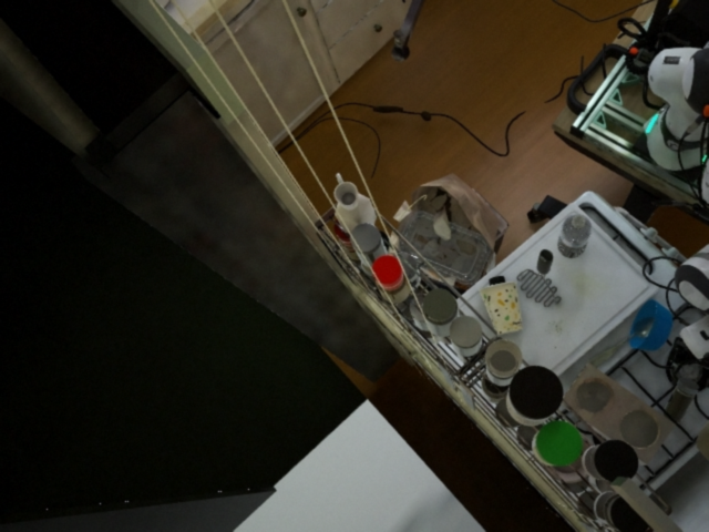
What is the distance between the camera and the potato masher at <544, 269>, in m? Reply in plain English.
Somewhere near 1.52 metres.

Out of the seasoning container at <538, 390> and the speckled cream cup at <510, 318>, which is closer in? Reply in plain English.
The seasoning container is closer to the camera.

For this photo, is the drawer at <332, 14> or the small round container at <497, 356> closer to the camera? Reply in plain English.
The small round container is nearer the lens.

Would you say the surface at <612, 164> is behind the surface at <501, 180>, depth-wise, from the camera's view?
no

Out of the surface at <500, 446> and the surface at <194, 187>, which is closer in? Reply in plain English.
It's the surface at <194, 187>.

Is the surface at <233, 353> more in the foreground than the surface at <372, 368>?
no

So how far is the drawer at <332, 14> from the surface at <500, 446>, in m? Reply in plain English.
Roughly 1.79 metres in a straight line.

